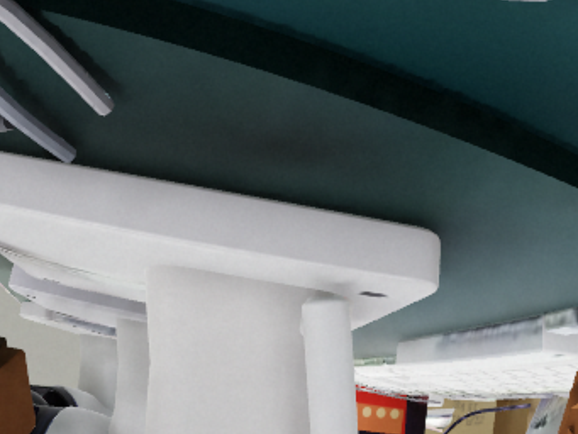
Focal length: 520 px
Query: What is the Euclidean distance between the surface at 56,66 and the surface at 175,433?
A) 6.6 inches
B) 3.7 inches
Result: B) 3.7 inches
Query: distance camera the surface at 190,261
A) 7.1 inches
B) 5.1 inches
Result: B) 5.1 inches
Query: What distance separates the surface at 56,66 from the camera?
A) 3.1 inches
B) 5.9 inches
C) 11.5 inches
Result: A) 3.1 inches
